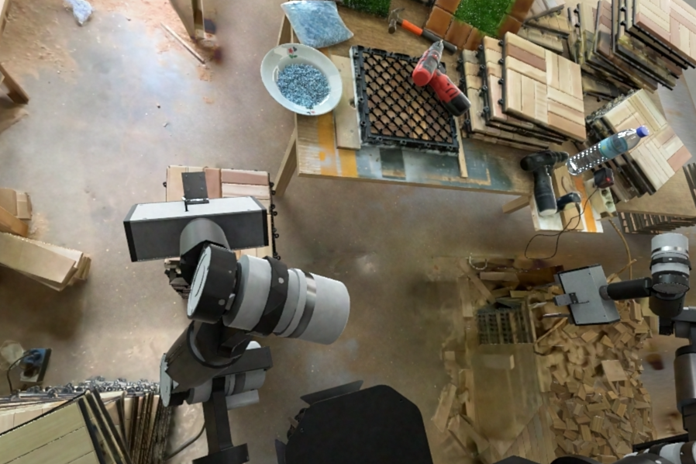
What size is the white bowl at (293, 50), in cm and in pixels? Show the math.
Physical size ≈ 21.8 cm
Edge pixels: (262, 59), (341, 98)
Size in the image = √((341 − 262)² + (98 − 59)²) = 88 px
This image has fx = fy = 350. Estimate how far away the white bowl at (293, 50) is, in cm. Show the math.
Distance = focal length × physical size / size in the image = 350 × 21.8 / 88 = 86.7 cm
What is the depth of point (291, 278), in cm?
26.5
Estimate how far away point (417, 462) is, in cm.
124.0
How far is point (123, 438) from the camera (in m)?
0.728
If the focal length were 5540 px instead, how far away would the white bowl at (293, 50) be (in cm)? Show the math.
Distance = focal length × physical size / size in the image = 5540 × 21.8 / 88 = 1372.4 cm
